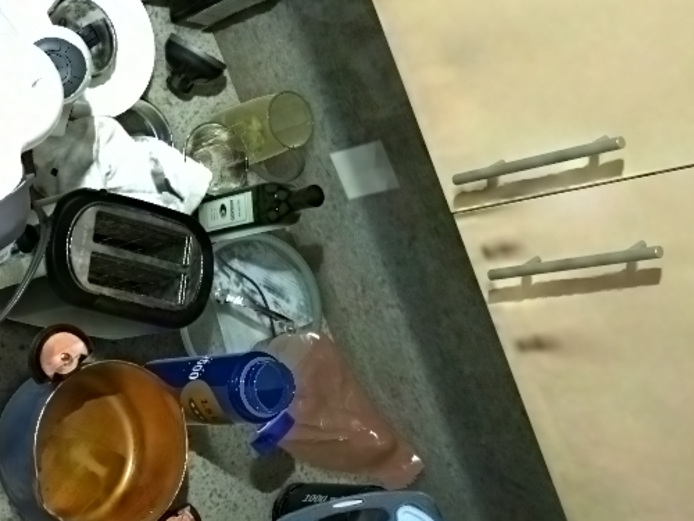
Of point column 181, row 491 and point column 505, row 271, the one farther from the camera is point column 181, row 491.
The copper lined pot seen at column 99, row 467 has a depth from the camera of 1.70 meters.
Seen from the camera, point column 412, row 404 lies at a depth of 1.93 meters.
